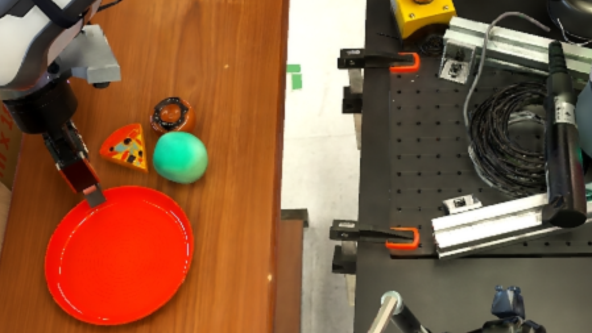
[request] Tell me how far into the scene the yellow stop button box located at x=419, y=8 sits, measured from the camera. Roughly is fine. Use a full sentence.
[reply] Relative to the camera, the yellow stop button box located at x=419, y=8 sits at a depth of 1.4 metres.
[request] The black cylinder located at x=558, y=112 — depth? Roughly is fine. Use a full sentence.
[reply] The camera depth at the black cylinder located at x=558, y=112 is 1.2 metres.
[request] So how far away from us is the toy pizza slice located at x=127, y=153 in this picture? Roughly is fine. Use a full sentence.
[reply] Seen from the camera, the toy pizza slice located at x=127, y=153 lies at a depth of 1.3 metres.
